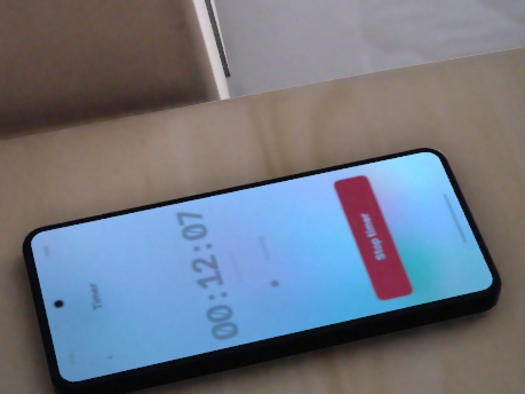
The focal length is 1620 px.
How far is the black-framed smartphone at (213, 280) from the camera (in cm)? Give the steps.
Physical size ≈ 16.2 cm
Endpoints: (37, 320), (476, 222)
Size in the image = √((476 − 37)² + (320 − 222)²) = 450 px
Distance = focal length × physical size / size in the image = 1620 × 16.2 / 450 = 58.3 cm
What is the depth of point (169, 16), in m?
0.608
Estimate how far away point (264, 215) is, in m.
0.594
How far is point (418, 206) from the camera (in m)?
0.596
